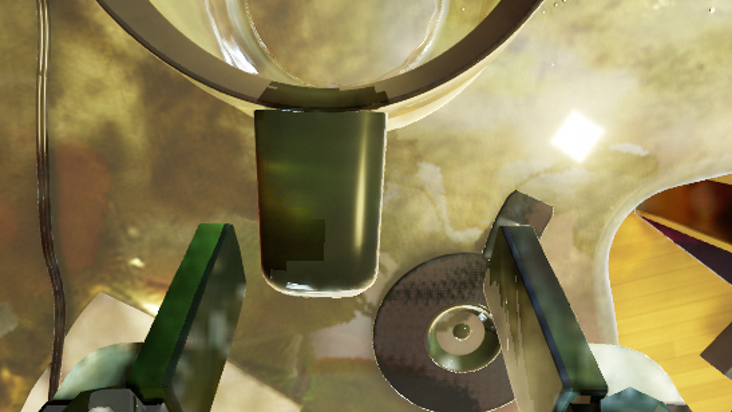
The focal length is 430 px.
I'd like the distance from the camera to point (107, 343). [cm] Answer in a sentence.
Point (107, 343) sits 28.8cm from the camera.
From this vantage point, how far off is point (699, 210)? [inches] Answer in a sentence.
Looking through the camera, point (699, 210) is about 31.0in away.
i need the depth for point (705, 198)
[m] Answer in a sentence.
The camera is separated from point (705, 198) by 0.791m.
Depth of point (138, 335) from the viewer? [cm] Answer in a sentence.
The estimated depth of point (138, 335) from the camera is 28.8cm.
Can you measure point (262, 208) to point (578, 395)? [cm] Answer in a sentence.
The 3D distance between point (262, 208) and point (578, 395) comes to 7.7cm.
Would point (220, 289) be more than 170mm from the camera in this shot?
no
